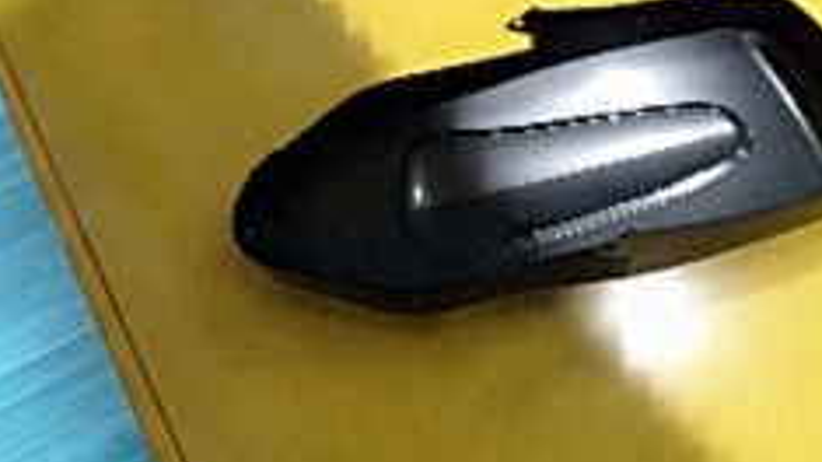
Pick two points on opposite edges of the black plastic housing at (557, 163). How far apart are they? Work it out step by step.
Physical size ≈ 14.8 cm
Edges: (528, 8), (580, 286)
Apparent size = sqrt((580 - 528)^2 + (286 - 8)^2) = 283 px
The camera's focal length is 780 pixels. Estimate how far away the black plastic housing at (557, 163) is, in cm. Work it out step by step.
Distance = focal length * physical size / apparent size = 780 * 14.8 / 283 = 40.8 cm
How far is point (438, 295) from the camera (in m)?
0.34
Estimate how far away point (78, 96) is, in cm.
45.5
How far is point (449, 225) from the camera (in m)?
0.39
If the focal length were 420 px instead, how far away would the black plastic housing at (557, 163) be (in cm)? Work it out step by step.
Distance = focal length * physical size / apparent size = 420 * 14.8 / 283 = 22.0 cm
